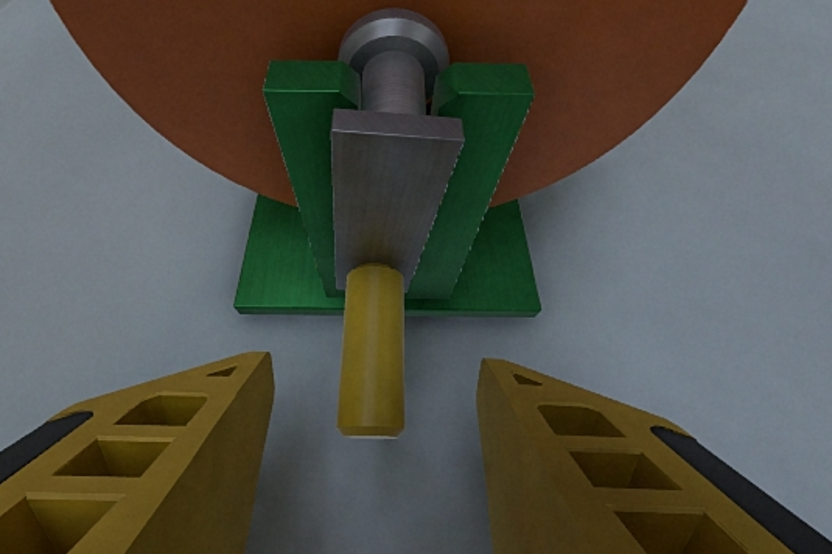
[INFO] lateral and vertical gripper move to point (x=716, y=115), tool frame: right: 172 millimeters / up: 32 millimeters
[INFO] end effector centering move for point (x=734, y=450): right: 113 millimeters / down: 49 millimeters
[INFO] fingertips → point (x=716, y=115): 225 millimeters
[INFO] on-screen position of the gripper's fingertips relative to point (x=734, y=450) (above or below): above
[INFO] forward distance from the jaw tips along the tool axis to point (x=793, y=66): 178 millimeters
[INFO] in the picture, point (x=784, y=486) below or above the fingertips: below
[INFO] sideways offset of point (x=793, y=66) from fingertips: right: 235 millimeters
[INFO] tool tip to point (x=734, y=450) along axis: 15 millimeters
